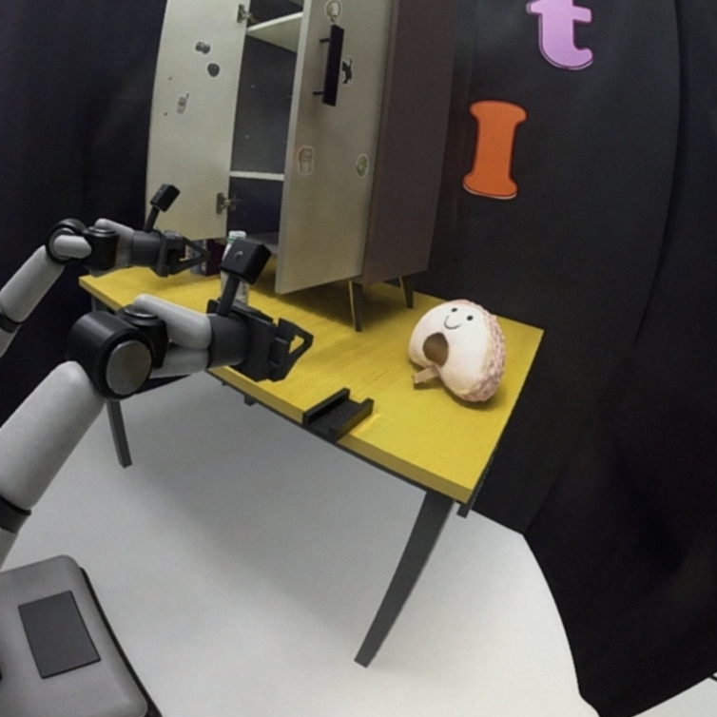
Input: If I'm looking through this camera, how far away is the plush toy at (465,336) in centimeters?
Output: 64.1 cm
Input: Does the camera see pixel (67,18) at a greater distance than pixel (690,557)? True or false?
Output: True
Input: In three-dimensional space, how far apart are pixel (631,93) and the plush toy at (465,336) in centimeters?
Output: 88.0 cm
